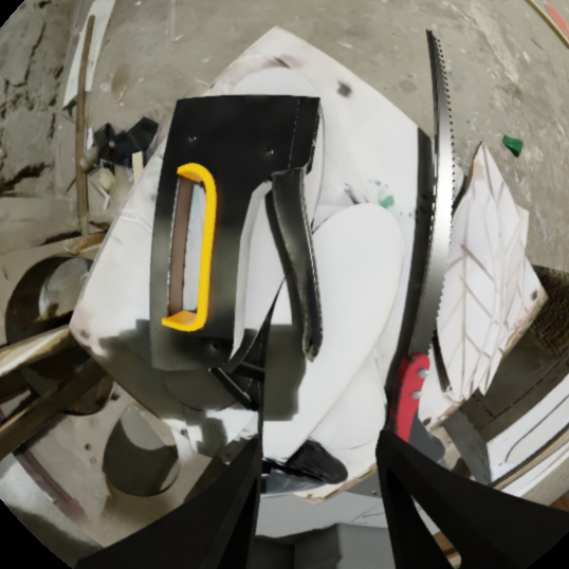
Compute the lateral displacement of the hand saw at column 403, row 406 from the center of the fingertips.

6.6 cm right

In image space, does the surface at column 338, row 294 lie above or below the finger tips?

above

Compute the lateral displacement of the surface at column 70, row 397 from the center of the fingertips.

31.0 cm left

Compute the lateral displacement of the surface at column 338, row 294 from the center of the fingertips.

1.6 cm right

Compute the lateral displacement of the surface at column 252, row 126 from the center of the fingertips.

3.2 cm left

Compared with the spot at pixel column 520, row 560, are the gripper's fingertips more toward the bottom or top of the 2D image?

top

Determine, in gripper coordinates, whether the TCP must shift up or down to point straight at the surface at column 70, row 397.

down

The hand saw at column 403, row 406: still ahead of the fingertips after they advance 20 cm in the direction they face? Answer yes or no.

no

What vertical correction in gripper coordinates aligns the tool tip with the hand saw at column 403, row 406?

4.6 cm down

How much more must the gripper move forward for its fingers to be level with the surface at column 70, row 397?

11.9 cm

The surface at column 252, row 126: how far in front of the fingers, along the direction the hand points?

6.4 cm

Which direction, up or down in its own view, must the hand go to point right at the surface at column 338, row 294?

up

